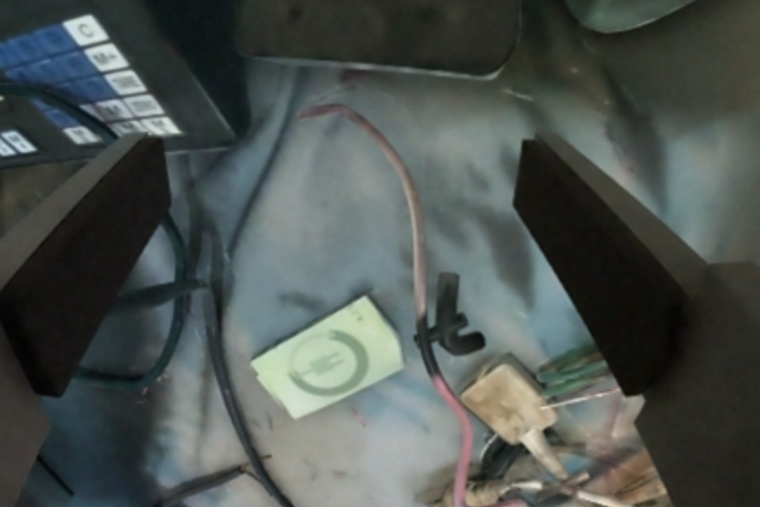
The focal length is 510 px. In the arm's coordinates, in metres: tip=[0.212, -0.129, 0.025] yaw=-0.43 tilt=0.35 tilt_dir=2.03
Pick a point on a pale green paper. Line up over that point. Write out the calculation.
Pale green paper: at (355, 338)
Spot straight below the gripper: (421, 121)
Gap right in the image ≈ -0.022 m
Gap up in the image ≈ -0.086 m
Image right, in the arm's axes = (cos(yaw), sin(yaw)) = (cos(-0.43), sin(-0.43)) = (0.909, -0.417)
Image up, in the arm's axes = (-sin(yaw), cos(yaw)) = (0.417, 0.909)
Move = gap right × image right + gap up × image up = -0.022 × (0.909, -0.417) + (-0.086) × (0.417, 0.909) = (-0.056, -0.069) m
Target = tip + move = (0.212, -0.129) + (-0.056, -0.069) = (0.156, -0.198) m
Distance to move = √((-0.056)² + (-0.069)²) = 0.089 m
Lined up before the move (within 0.02 m)? 0.089 ≥ 0.02, so no
